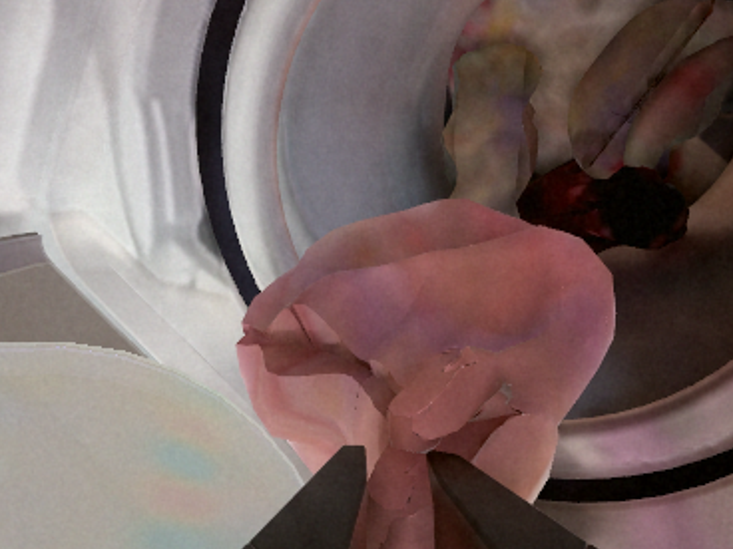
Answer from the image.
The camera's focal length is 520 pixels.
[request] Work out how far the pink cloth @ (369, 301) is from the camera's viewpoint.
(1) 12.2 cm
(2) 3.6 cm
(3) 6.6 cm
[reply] (1)
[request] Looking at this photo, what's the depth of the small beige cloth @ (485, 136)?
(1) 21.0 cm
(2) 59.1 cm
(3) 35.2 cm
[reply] (3)
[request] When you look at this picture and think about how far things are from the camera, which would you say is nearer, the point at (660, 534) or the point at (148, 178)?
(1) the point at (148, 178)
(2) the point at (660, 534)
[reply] (2)
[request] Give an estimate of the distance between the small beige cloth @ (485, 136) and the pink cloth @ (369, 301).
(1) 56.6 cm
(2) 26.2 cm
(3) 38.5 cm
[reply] (2)
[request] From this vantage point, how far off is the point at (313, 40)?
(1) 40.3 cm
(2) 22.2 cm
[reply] (2)
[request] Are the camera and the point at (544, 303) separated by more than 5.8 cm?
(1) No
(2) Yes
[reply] (2)
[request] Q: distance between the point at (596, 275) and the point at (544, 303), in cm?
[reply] 1.4 cm
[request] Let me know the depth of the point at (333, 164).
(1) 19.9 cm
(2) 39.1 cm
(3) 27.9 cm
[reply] (3)
